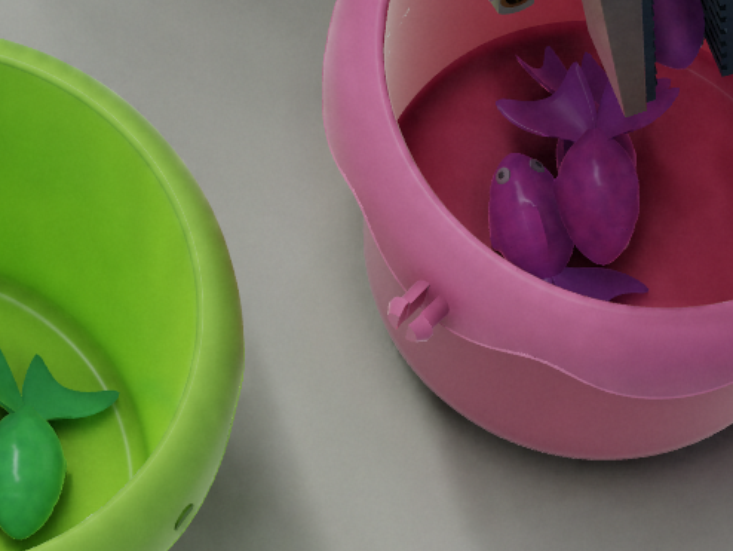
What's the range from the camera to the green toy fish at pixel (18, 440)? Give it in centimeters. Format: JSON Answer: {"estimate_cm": 118}
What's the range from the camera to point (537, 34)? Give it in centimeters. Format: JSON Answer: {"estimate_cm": 123}
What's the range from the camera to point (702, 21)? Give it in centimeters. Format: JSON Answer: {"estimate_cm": 112}
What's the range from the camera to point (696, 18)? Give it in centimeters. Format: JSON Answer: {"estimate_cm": 112}
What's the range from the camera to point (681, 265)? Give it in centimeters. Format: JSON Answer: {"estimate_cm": 122}
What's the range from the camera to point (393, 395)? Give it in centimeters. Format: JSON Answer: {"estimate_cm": 121}
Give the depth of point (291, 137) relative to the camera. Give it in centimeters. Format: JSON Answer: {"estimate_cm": 123}
